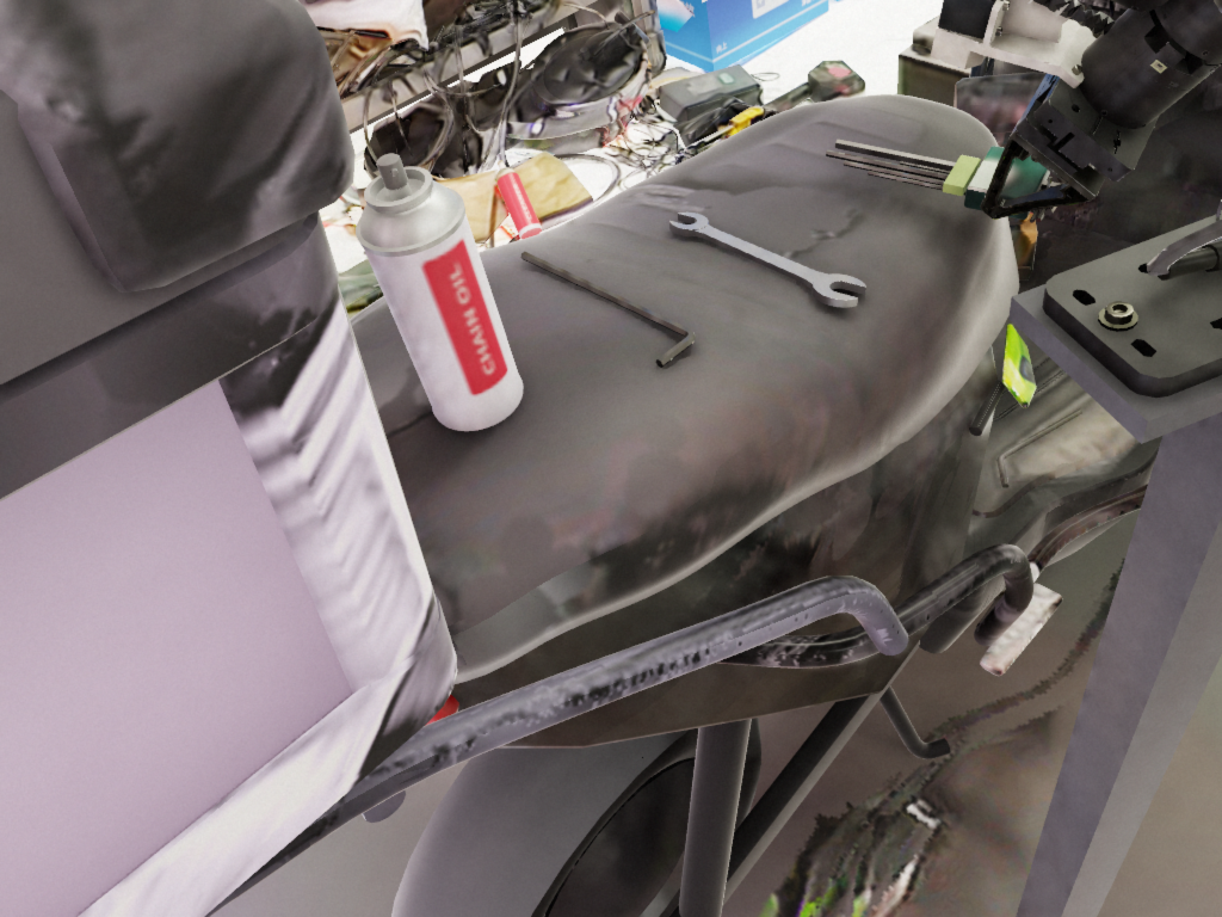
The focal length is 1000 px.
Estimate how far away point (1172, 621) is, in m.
0.54
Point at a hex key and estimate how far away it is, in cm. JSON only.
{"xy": [603, 291], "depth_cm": 61.2}
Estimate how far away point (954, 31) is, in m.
0.60
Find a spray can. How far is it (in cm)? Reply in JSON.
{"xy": [400, 214], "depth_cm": 45.0}
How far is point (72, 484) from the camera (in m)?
0.24
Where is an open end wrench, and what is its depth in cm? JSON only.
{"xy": [722, 239], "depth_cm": 68.8}
